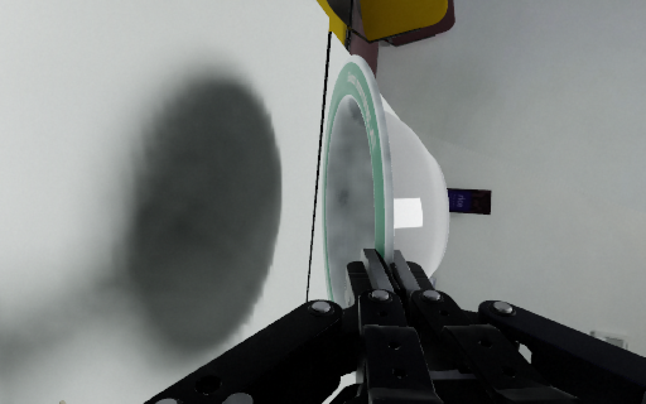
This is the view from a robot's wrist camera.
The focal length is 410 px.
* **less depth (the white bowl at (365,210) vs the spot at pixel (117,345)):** the spot at pixel (117,345)
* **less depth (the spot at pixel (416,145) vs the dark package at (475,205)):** the spot at pixel (416,145)
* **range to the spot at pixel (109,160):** 16 cm
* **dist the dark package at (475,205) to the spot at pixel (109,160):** 166 cm
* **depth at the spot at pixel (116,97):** 16 cm
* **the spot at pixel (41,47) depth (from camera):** 13 cm
